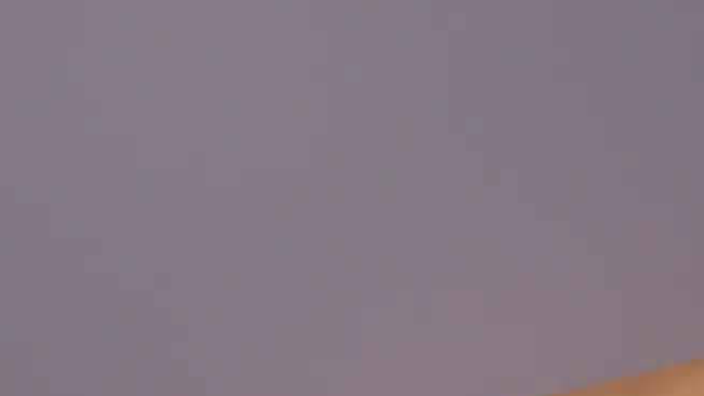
(1) Depth of the point at x=360, y=325 from the viewer? Tell me briefly.
Solution: About 49.8 centimetres.
(2) 40 centimetres — is the point at x=367, y=260 closer than that to the camera? Write 1 for yes and 0 for no.
Solution: 0
(3) From this vantage point, how far off is the point at x=239, y=169? Tell me briefly.
Solution: 45.1 centimetres.
